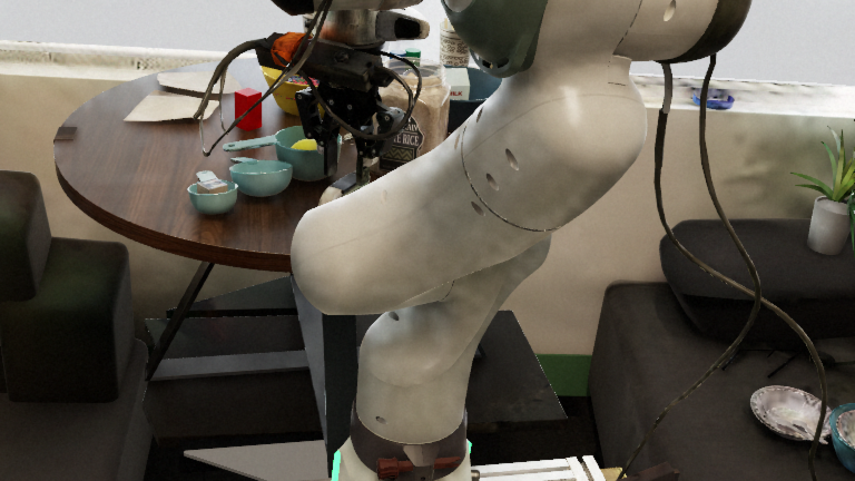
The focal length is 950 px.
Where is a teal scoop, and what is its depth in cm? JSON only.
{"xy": [246, 178], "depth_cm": 121.4}
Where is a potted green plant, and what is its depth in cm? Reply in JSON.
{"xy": [827, 239], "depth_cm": 223.8}
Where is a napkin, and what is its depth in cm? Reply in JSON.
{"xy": [160, 106], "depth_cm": 151.7}
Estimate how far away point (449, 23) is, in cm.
222.1
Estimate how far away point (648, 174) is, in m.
2.40
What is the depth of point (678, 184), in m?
2.42
